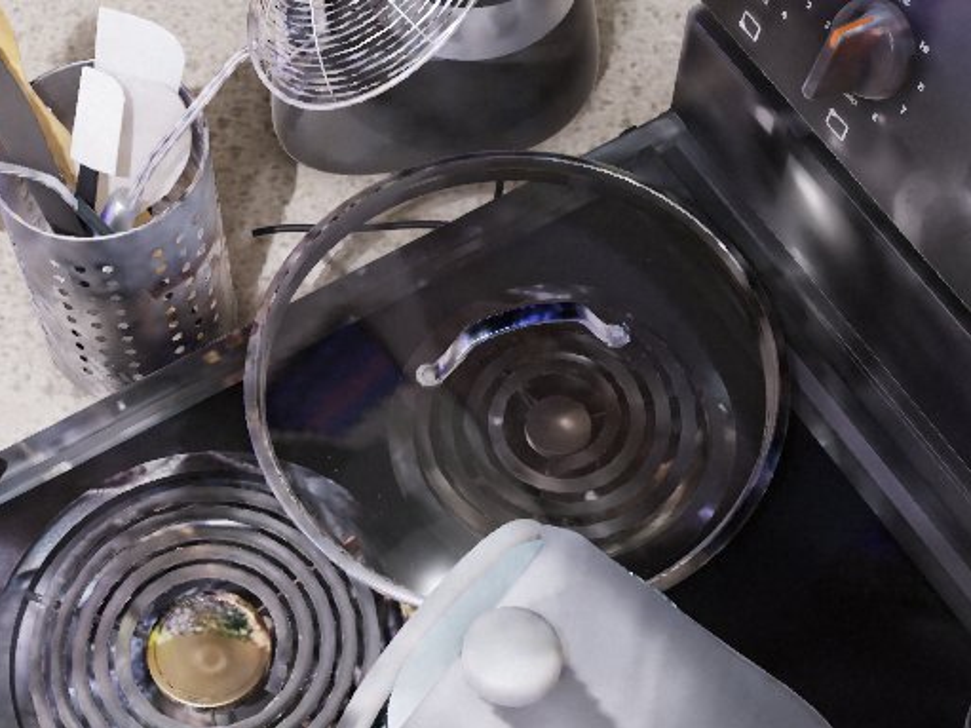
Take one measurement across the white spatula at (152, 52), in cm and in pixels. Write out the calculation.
Actual span: about 4.7 cm
Opposite edges: (97, 39), (184, 60)
Span in pixels = sqrt((184 - 97)^2 + (60 - 39)^2) = 89 px
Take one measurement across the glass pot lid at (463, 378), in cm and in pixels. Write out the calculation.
Actual span: about 29.3 cm
Opposite edges: (243, 392), (786, 358)
Span in pixels = sqrt((786 - 243)^2 + (392 - 358)^2) = 544 px
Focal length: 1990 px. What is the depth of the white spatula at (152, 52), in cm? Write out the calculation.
Distance from the camera = focal length * actual span / span in pixels = 1990 * 4.7 / 89 = 105.1 cm
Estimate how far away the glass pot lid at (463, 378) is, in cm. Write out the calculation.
Distance from the camera = focal length * actual span / span in pixels = 1990 * 29.3 / 544 = 107.2 cm
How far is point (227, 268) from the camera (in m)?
1.15
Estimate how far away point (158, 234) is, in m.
1.04
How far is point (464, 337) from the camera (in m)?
1.03
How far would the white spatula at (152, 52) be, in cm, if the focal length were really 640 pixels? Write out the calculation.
Distance from the camera = focal length * actual span / span in pixels = 640 * 4.7 / 89 = 33.8 cm
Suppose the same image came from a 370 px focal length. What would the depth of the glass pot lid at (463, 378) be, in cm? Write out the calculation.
Distance from the camera = focal length * actual span / span in pixels = 370 * 29.3 / 544 = 19.9 cm
